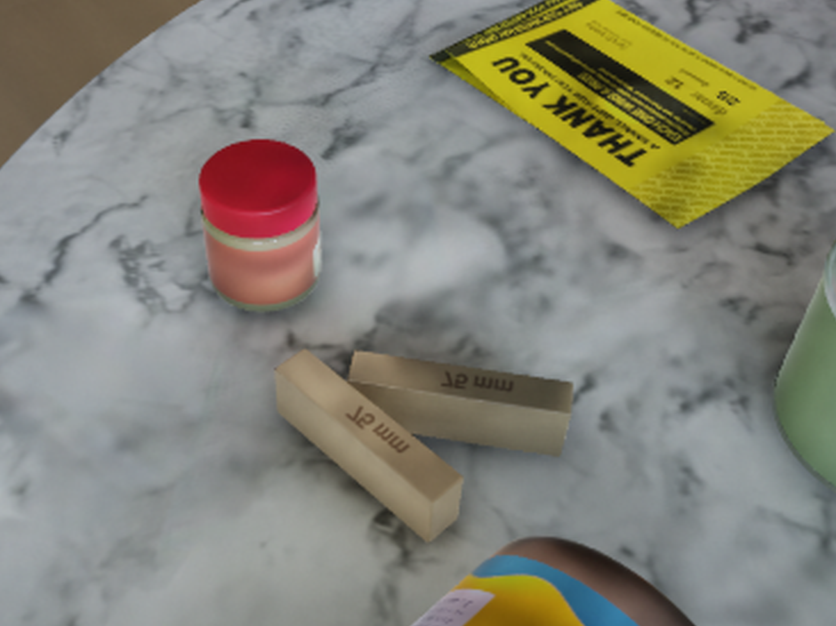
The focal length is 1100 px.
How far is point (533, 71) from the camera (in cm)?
52.8
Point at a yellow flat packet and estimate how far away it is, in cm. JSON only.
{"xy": [670, 110], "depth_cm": 50.5}
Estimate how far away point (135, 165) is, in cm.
49.7
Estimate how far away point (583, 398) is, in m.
0.40
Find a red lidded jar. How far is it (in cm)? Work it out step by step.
Position in the image: (288, 254)
Opposite edges: (208, 262), (319, 251)
Size in pixels = sqrt((319 - 208)**2 + (262 - 251)**2) = 112 px
Actual size ~ 4.3 cm
Depth = focal length * actual size / size in pixels = 1100 * 4.3 / 112 = 42.2 cm
